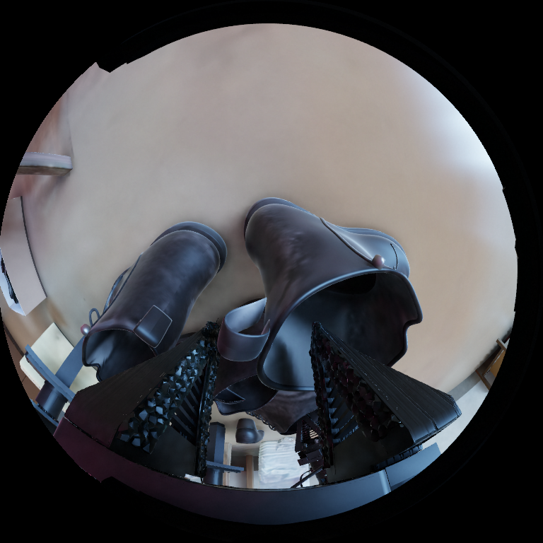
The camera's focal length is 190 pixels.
Tell which is farther away: the spot at (x=282, y=483) or the spot at (x=214, y=325). Reply in plain English.
Answer: It would be the spot at (x=282, y=483).
Camera distance of the tall black boot at (x=314, y=249)? Reply in plain English.
Answer: Estimated at 103 millimetres.
How far away from the viewer does the spot at (x=273, y=314) sit? Reply in plain English.
Answer: Roughly 75 millimetres from the viewpoint.
